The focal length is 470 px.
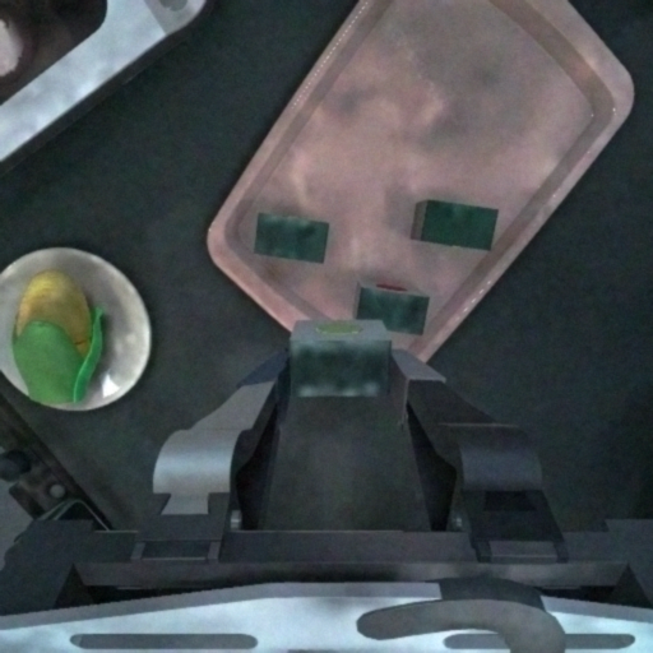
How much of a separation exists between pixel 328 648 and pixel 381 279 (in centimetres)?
21.5

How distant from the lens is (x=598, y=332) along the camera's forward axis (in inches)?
11.52

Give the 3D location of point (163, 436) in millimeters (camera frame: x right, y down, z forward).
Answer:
(-106, 72, 309)

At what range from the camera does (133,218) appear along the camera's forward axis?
28.0 cm

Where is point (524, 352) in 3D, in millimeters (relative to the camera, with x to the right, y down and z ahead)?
(123, 16, 296)

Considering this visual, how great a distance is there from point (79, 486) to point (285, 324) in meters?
0.18

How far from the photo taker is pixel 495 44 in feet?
0.84

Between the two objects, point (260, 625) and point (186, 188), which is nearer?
point (260, 625)

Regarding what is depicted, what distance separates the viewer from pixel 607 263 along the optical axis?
28.4cm

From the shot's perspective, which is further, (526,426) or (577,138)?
(526,426)

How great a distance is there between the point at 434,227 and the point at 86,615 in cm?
21.1

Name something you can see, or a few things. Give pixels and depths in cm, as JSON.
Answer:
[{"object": "green sushi slice", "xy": [286, 231], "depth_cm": 24.3}, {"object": "dark green block", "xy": [324, 346], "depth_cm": 17.0}, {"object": "toy vegetable", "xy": [40, 325], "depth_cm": 24.4}]

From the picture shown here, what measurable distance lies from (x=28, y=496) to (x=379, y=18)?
36.9cm

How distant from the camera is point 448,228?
9.52 inches

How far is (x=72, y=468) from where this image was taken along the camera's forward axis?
31.3cm

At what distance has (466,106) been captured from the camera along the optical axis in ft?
0.87

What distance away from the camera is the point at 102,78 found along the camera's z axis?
234 millimetres

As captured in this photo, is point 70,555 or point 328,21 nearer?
point 70,555
